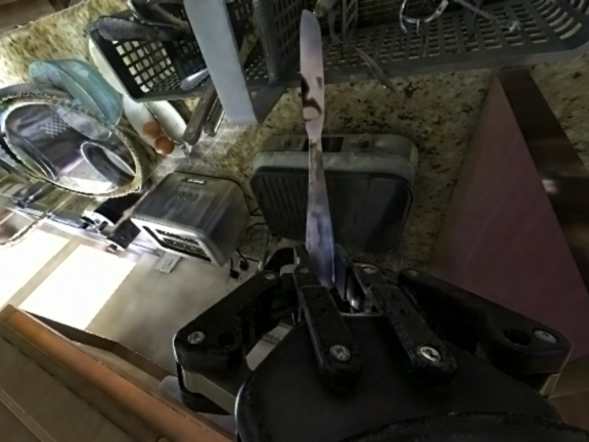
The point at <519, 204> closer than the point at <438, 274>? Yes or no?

Yes.

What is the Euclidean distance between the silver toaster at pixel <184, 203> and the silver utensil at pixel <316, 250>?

Approximately 515 mm.

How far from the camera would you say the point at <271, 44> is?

Approximately 232 mm.

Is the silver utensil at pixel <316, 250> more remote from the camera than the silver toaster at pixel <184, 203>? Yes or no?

No.

